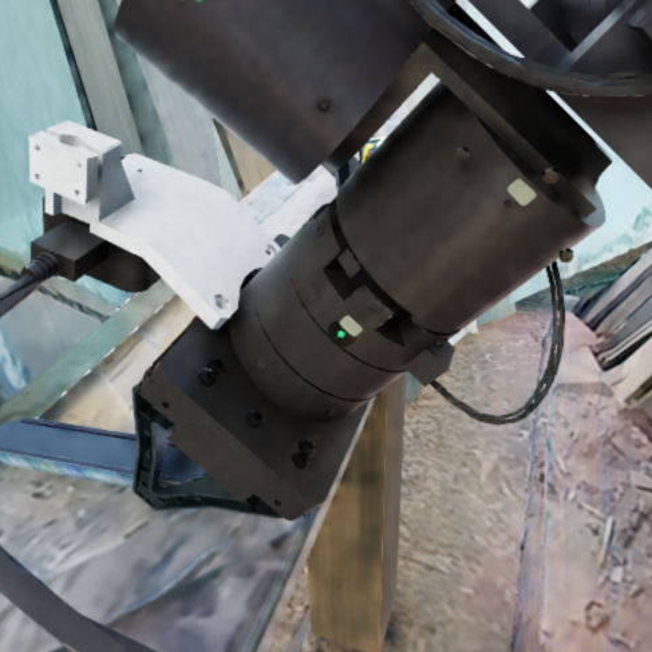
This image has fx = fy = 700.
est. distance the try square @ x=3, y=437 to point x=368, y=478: 16.2 inches
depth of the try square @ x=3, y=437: 12.6 inches
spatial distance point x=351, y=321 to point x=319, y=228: 1.1 inches
